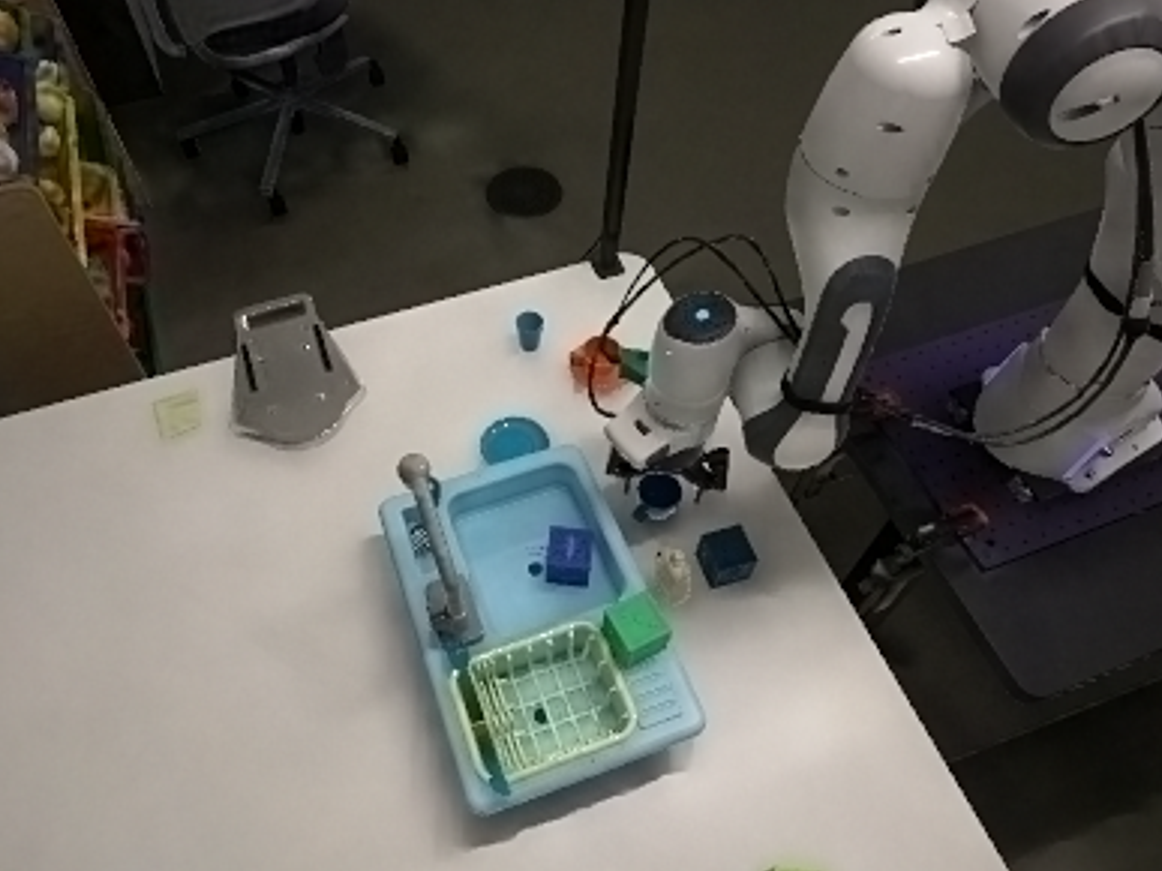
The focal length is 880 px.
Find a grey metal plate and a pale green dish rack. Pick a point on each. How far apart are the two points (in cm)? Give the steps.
Grey metal plate: pixel (274, 376), depth ~ 129.5 cm
Pale green dish rack: pixel (568, 755), depth ~ 91.2 cm
Gap across the image ~ 58.7 cm
Depth gap = 129.5 - 91.2 = 38.3 cm
Distance = sqrt(gap across the image**2 + depth gap**2) = sqrt(58.7**2 + 38.3**2) = 70.1 cm
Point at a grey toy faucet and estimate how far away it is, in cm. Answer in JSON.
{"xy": [460, 611], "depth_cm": 94.1}
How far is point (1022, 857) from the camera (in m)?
1.54
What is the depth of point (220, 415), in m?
1.29
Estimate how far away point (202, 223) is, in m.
2.45
